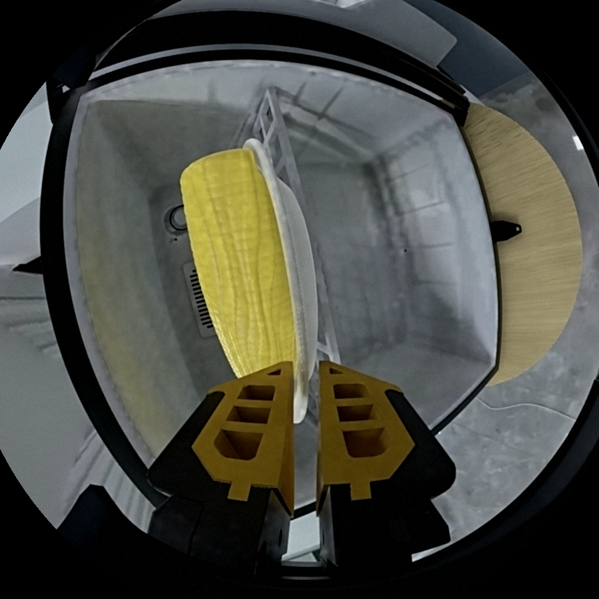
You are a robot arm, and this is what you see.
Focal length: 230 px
### If I'm looking through this camera, how far away is the white round plate near (299,276)? Use mm. Use a full sentence.
The depth of the white round plate near (299,276) is 86 millimetres.

### Can you tell how far point (236,155) is from the camera? Use mm. Use a full sentence.
The camera's distance to point (236,155) comes out to 76 millimetres.

### Point (436,395) or point (236,311), farther from camera? Use a full sentence.
Ranking point (436,395) and point (236,311) by depth, the farther comes out as point (436,395).

### Please report how much more distance separates the camera from point (375,339) than from point (73,245). Use mm. Use a full sentence.
The camera's distance to point (375,339) is greater than its distance to point (73,245) by 329 millimetres.

### distance camera point (252,324)
Use mm. Use a full sentence.
The depth at point (252,324) is 109 millimetres.

### Depth of point (250,119) from the viewer? Use mm. Use a full sentence.
The range from the camera to point (250,119) is 186 millimetres.

### How long would a straight line from point (252,324) to the white round plate near (299,276) be? Use mm. Use a full sentence.
Going straight from point (252,324) to the white round plate near (299,276) covers 38 millimetres.

